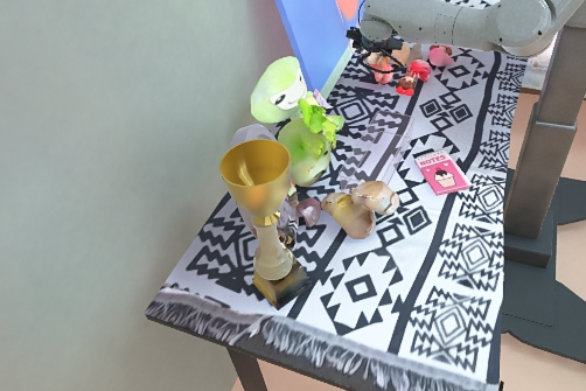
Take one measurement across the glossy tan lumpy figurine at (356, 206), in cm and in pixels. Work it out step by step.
Physical size ≈ 12.3 cm
Opposite edges: (339, 224), (382, 181)
Apparent size = sqrt((382 - 339)^2 + (224 - 181)^2) = 61 px
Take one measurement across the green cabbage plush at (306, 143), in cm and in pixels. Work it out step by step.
Physical size ≈ 13.7 cm
Opposite edges: (281, 128), (330, 158)
Apparent size = sqrt((330 - 281)^2 + (158 - 128)^2) = 57 px
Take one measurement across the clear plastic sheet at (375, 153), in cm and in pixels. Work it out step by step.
Physical size ≈ 10.7 cm
Opposite edges: (357, 142), (396, 166)
Apparent size = sqrt((396 - 357)^2 + (166 - 142)^2) = 46 px
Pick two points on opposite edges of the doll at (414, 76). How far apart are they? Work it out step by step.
Physical size ≈ 11.5 cm
Opposite edges: (403, 94), (426, 61)
Apparent size = sqrt((426 - 403)^2 + (94 - 61)^2) = 40 px
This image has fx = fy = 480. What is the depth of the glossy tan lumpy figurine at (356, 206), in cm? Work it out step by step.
Depth = focal length * physical size / apparent size = 480 * 12.3 / 61 = 96.8 cm
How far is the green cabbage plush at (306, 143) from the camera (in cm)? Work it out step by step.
Depth = focal length * physical size / apparent size = 480 * 13.7 / 57 = 115.4 cm
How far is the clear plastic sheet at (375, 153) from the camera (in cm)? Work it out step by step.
Depth = focal length * physical size / apparent size = 480 * 10.7 / 46 = 111.7 cm
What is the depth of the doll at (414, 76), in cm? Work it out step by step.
Depth = focal length * physical size / apparent size = 480 * 11.5 / 40 = 138.0 cm
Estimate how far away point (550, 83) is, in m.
1.297
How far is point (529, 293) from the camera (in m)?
1.619
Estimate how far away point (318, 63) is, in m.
1.319
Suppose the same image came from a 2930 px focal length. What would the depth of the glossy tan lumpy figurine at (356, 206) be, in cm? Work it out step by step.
Depth = focal length * physical size / apparent size = 2930 * 12.3 / 61 = 590.8 cm
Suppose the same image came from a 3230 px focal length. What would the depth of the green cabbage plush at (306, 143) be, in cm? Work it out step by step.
Depth = focal length * physical size / apparent size = 3230 * 13.7 / 57 = 776.3 cm
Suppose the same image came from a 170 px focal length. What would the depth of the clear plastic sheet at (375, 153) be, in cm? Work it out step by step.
Depth = focal length * physical size / apparent size = 170 * 10.7 / 46 = 39.5 cm
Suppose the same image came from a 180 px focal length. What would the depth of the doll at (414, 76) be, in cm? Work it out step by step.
Depth = focal length * physical size / apparent size = 180 * 11.5 / 40 = 51.8 cm
